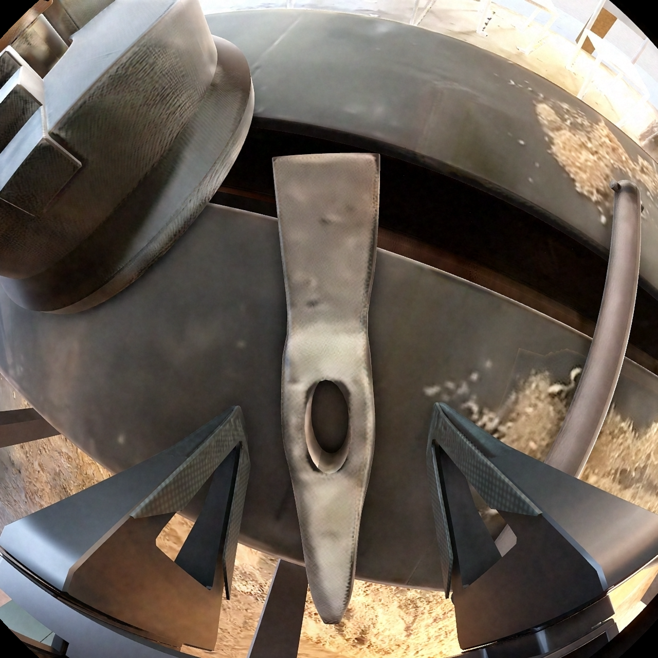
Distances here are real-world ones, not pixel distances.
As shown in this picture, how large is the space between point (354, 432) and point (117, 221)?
0.117 m

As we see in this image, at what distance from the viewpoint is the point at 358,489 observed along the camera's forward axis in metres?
0.087

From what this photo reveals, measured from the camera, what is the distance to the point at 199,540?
68mm

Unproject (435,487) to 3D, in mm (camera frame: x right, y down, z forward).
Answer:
(33, 49, 81)

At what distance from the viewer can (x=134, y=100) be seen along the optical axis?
0.209 feet

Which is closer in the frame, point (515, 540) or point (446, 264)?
point (515, 540)

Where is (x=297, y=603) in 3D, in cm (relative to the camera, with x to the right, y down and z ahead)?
(-3.5, 30.7, 23.9)

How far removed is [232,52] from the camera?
0.354 ft

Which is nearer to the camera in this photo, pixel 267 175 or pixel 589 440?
pixel 589 440

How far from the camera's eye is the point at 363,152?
0.223 m

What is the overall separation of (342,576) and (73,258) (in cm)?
15.6

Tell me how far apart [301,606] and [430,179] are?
1.485 ft

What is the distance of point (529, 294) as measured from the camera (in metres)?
0.338

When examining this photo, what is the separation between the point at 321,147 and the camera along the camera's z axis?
0.233 m

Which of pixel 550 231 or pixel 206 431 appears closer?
pixel 206 431

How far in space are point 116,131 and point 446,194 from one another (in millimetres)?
252

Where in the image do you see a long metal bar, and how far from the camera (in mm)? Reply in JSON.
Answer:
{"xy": [616, 299], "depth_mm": 96}

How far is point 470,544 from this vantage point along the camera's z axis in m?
0.065
